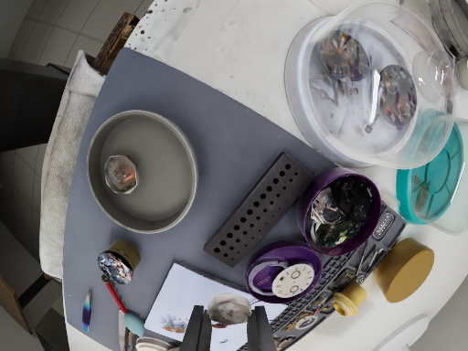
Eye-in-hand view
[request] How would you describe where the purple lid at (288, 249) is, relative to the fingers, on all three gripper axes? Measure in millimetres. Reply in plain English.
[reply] About 37 mm to the right, 9 mm up and 51 mm forward.
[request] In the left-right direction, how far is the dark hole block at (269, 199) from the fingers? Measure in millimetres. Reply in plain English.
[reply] Maybe 21 mm to the right.
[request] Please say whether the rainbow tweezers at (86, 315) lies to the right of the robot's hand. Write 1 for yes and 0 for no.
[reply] 0
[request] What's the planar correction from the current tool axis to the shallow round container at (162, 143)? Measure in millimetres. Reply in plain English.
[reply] The sideways and vertical offset from the gripper's axis to the shallow round container at (162, 143) is 37 mm to the left and 75 mm up.
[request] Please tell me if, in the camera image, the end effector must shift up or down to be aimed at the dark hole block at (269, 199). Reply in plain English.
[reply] That's a move up.
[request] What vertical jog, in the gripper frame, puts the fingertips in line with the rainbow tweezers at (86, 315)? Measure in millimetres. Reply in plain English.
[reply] Move 102 mm down.
